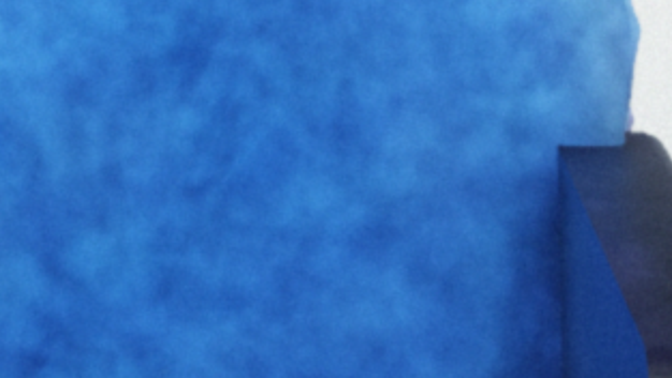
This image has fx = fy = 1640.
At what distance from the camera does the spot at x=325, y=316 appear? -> 95 millimetres.
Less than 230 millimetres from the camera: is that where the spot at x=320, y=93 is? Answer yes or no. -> Yes.
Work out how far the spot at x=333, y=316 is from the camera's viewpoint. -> 95 millimetres.
